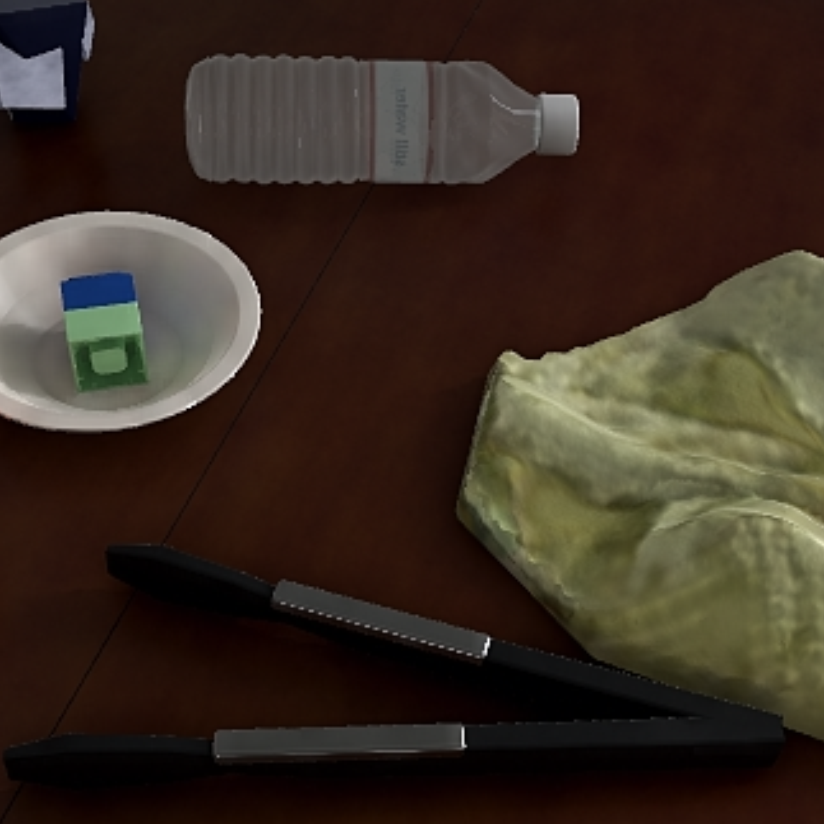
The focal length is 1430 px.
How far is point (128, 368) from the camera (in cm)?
63.4
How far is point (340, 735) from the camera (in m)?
0.502
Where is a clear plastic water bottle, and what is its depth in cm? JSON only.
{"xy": [335, 136], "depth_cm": 69.3}
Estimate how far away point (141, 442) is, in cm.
61.7
